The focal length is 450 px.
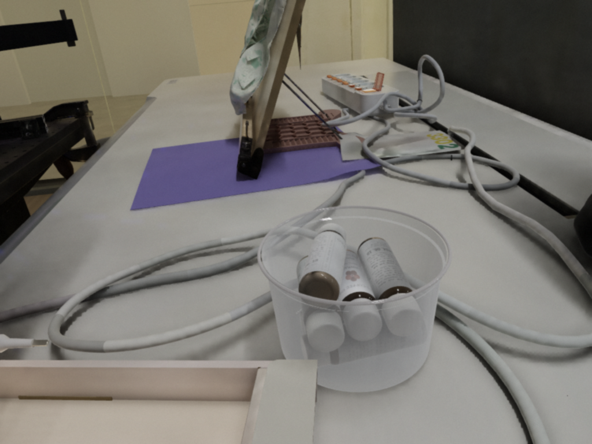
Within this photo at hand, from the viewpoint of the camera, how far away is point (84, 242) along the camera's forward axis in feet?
1.55

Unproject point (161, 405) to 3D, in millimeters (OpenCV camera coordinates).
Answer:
(-80, 109, 266)

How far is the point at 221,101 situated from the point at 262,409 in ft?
3.19

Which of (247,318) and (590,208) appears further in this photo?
(590,208)

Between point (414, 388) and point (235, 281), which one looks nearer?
point (414, 388)

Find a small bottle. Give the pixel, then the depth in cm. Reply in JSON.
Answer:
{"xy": [325, 274], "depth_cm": 25.1}

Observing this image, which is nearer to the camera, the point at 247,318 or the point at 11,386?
the point at 11,386

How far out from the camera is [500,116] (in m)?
0.77

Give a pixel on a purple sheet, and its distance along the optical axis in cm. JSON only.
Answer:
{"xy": [169, 180], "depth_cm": 61.9}

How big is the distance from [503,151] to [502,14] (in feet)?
1.22

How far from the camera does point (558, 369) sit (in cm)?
26.9

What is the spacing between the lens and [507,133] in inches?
26.87

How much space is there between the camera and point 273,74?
572mm

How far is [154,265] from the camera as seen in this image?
0.40m

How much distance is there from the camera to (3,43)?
91.2 centimetres

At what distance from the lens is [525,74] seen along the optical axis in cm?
78.3

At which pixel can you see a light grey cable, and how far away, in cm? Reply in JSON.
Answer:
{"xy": [137, 285], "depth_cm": 37.9}

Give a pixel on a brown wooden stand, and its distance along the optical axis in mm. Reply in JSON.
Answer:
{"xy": [296, 135], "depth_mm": 738}

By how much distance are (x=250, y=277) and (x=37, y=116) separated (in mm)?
655

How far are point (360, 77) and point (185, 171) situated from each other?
530mm

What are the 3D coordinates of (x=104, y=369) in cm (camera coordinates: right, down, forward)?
(-11.3, 8.6, 26.3)
